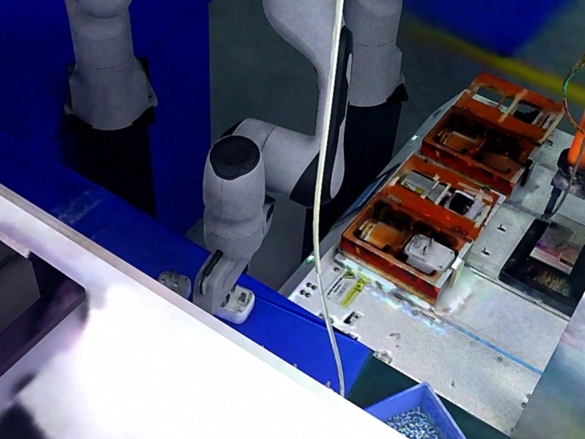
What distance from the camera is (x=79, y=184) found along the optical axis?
1587 mm

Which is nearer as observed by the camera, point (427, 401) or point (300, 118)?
point (427, 401)

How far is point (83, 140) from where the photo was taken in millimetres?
1696

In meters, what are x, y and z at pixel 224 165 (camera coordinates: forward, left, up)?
(1.159, 0.092, 0.072)

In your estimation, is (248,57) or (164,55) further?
(248,57)

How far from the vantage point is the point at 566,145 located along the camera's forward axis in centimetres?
177.8

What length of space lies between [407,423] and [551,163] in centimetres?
69.3

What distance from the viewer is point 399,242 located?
1.536 meters

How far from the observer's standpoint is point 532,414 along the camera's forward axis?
49.20 inches

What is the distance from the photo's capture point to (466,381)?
1.399 metres

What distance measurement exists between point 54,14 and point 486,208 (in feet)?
3.500

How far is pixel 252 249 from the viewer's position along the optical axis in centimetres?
127.2

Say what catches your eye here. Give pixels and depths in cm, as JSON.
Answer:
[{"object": "hose", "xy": [321, 161], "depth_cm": 89.6}]

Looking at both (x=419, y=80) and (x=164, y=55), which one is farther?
(x=419, y=80)

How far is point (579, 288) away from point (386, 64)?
0.578 metres

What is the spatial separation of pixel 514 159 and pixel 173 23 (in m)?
0.810

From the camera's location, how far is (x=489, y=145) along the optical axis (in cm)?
170.5

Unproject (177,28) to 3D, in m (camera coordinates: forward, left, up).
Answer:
(1.972, 0.263, 0.438)
